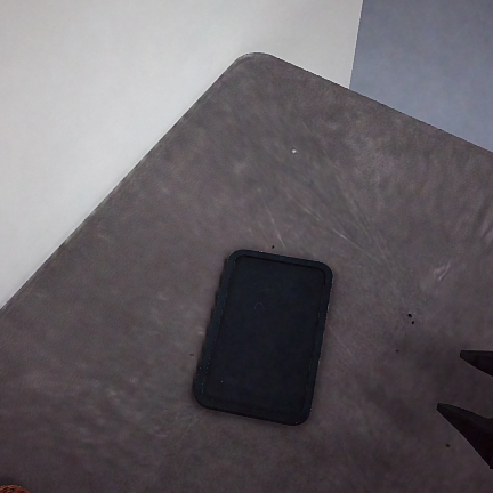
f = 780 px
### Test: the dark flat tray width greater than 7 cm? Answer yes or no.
Yes.

